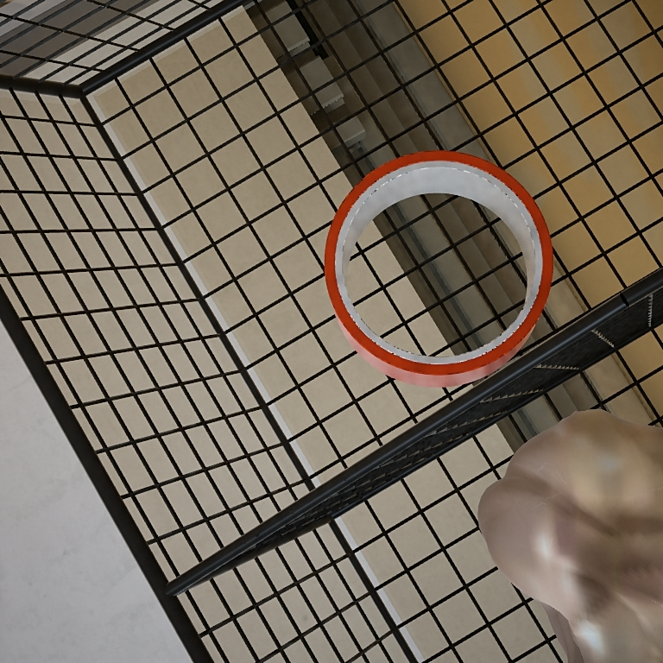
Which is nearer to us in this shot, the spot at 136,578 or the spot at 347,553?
The spot at 136,578 and the spot at 347,553 differ in depth, and the closer of them is the spot at 347,553.
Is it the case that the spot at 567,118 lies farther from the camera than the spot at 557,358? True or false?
true
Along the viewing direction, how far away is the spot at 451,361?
The camera sees the spot at 451,361 at a depth of 34.3 centimeters.
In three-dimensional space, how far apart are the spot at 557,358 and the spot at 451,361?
The Euclidean distance from the spot at 557,358 to the spot at 451,361 measures 5.5 centimeters.
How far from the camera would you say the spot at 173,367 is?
The depth of the spot at 173,367 is 34.2 centimeters.
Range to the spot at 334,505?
The spot at 334,505 is at a depth of 32.7 centimeters.
